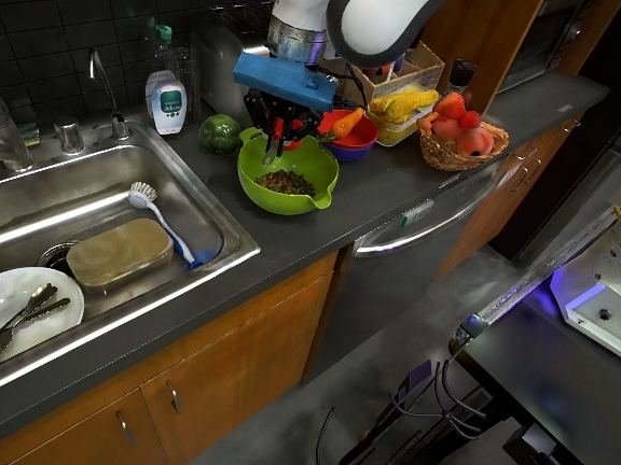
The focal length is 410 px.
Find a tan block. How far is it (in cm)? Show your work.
Pixel: (140, 244)
Edges: (67, 276), (169, 225)
Size in pixels = sqrt((169 - 67)**2 + (276 - 225)**2) = 114 px
Physical size ~ 20.3 cm
Distance from the camera = focal length * physical size / size in pixels = 410 * 20.3 / 114 = 73.0 cm
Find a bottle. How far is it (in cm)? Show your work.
Pixel: (174, 110)
Edges: (166, 44), (166, 141)
Size in pixels = 141 - 44 = 97 px
Physical size ~ 20.1 cm
Distance from the camera = focal length * physical size / size in pixels = 410 * 20.1 / 97 = 85.0 cm
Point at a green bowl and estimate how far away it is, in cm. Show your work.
Pixel: (314, 166)
Edges: (237, 166), (336, 180)
Size in pixels = sqrt((336 - 237)**2 + (180 - 166)**2) = 100 px
Physical size ~ 18.8 cm
Distance from the camera = focal length * physical size / size in pixels = 410 * 18.8 / 100 = 77.1 cm
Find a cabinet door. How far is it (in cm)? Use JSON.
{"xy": [196, 405], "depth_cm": 90.3}
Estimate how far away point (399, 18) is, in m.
0.419
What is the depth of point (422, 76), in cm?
111.3
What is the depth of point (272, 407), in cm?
137.4
